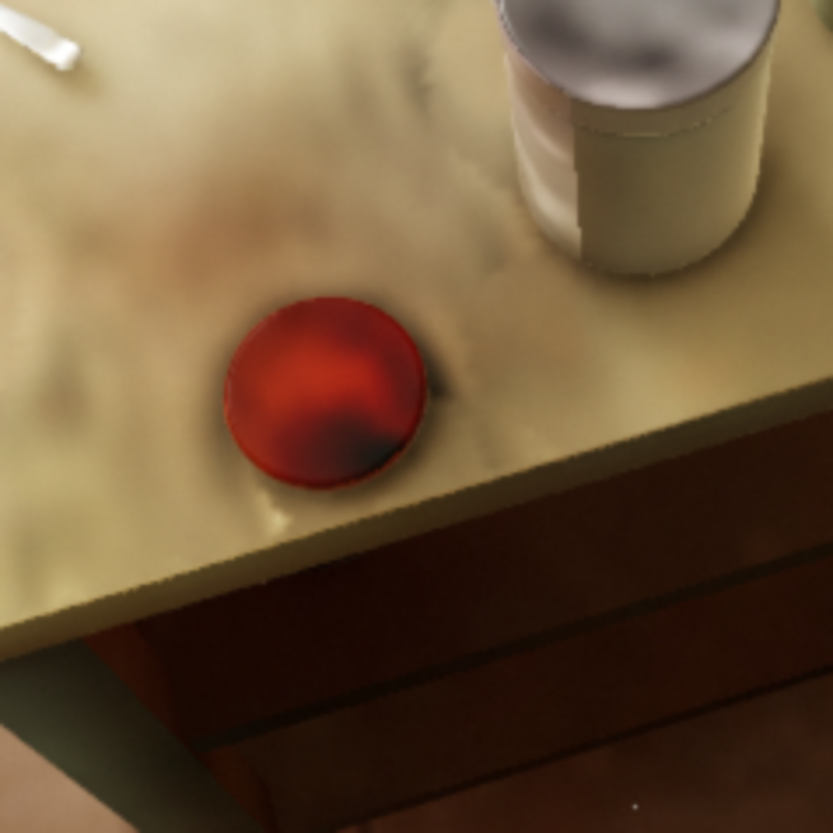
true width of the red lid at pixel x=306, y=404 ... 7.3 centimetres
